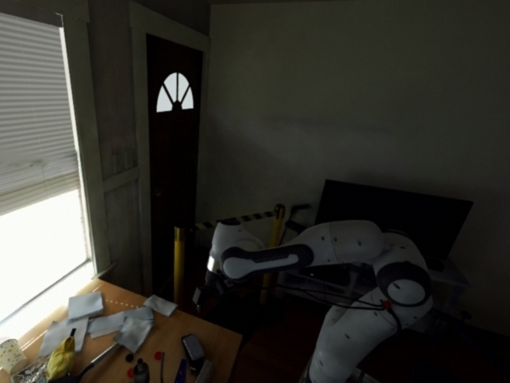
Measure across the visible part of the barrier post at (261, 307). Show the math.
Real size ≈ 34.5 cm
Edges: (249, 292), (274, 323)
Apparent size = √((274 − 249)² + (323 − 292)²) = 40 px
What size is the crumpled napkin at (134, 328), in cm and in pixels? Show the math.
Real size ≈ 14.5 cm
Edges: (123, 346), (141, 319)
Apparent size = √((141 − 123)² + (346 − 319)²) = 32 px
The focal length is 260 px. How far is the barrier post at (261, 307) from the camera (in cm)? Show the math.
Distance from the camera = focal length × real size ÷ apparent size = 260 × 34.5 ÷ 40 = 224.2 cm
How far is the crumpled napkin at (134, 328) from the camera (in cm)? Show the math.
Distance from the camera = focal length × real size ÷ apparent size = 260 × 14.5 ÷ 32 = 117.8 cm
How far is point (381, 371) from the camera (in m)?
1.87
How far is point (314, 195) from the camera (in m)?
2.44
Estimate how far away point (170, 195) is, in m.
2.32
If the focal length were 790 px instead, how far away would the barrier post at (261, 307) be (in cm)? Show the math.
Distance from the camera = focal length × real size ÷ apparent size = 790 × 34.5 ÷ 40 = 681.4 cm
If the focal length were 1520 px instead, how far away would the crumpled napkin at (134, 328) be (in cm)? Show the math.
Distance from the camera = focal length × real size ÷ apparent size = 1520 × 14.5 ÷ 32 = 688.8 cm
